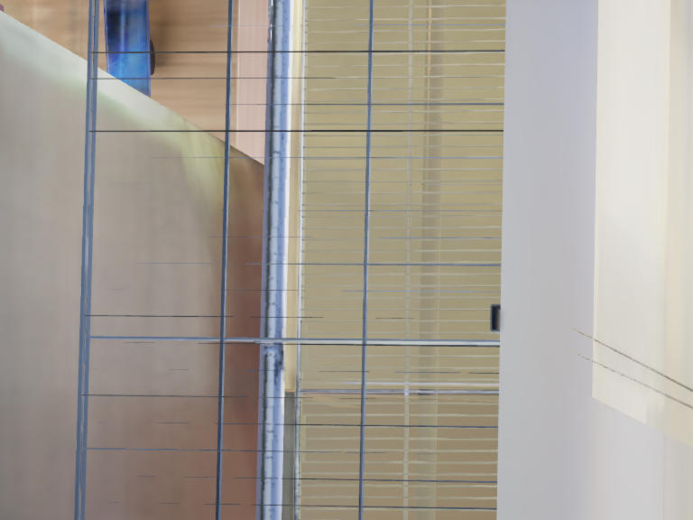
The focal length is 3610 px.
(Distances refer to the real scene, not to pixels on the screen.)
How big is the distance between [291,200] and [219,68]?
3.690ft

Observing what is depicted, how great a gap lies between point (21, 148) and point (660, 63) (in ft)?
2.527

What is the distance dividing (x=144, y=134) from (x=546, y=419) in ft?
4.654

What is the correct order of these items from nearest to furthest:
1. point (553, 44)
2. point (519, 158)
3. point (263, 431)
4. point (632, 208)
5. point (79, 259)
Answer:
1. point (519, 158)
2. point (553, 44)
3. point (263, 431)
4. point (632, 208)
5. point (79, 259)

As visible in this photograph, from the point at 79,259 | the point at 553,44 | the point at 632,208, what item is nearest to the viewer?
the point at 553,44

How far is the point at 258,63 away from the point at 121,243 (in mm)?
1114

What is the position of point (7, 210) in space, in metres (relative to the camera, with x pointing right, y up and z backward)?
(-0.364, 0.053, -3.881)

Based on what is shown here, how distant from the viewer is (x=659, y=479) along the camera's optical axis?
4211 millimetres

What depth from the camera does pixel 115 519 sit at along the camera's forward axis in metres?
4.325

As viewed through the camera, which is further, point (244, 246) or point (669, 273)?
point (244, 246)

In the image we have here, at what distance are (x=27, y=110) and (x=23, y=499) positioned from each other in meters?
0.425

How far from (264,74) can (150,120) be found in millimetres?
933

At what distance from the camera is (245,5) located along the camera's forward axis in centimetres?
544.7

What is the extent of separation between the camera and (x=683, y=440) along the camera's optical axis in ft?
14.863

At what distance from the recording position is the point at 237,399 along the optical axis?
5001 mm

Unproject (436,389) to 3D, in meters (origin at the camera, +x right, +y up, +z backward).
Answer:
(0.109, -0.158, -4.400)

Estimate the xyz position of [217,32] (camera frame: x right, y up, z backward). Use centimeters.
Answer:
(-19.4, 34.4, -545.9)

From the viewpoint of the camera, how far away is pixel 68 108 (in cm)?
412.8

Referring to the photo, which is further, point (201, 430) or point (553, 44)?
point (201, 430)

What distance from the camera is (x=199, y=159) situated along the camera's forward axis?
478.2cm

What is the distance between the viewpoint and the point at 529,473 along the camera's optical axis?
305.1 cm

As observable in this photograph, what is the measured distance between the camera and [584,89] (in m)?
3.436

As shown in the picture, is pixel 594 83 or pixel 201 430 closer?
pixel 594 83
